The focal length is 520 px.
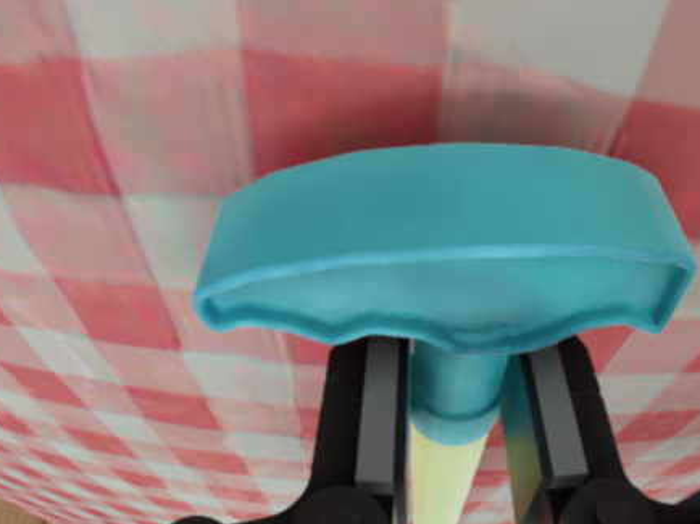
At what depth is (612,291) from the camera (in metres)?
0.062

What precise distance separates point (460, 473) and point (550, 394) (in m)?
0.052

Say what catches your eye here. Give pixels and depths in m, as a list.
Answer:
- toy pump (457, 289): 0.062 m

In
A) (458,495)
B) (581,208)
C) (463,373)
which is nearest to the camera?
(581,208)

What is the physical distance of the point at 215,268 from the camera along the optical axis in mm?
63

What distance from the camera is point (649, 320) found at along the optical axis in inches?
2.56

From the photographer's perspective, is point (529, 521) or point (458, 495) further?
point (458, 495)

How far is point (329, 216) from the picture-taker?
0.196 feet

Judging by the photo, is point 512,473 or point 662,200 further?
point 512,473

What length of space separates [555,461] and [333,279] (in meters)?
0.039

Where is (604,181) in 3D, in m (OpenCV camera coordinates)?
(0.032, -0.010, 0.059)

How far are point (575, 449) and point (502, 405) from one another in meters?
0.029

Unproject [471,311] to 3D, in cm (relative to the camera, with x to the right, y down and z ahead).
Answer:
(1.6, 0.7, 6.6)

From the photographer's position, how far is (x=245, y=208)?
68 mm

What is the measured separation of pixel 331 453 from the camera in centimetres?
7.2

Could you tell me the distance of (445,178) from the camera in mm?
60

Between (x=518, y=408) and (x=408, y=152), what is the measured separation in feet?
0.147

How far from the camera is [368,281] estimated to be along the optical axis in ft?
0.203
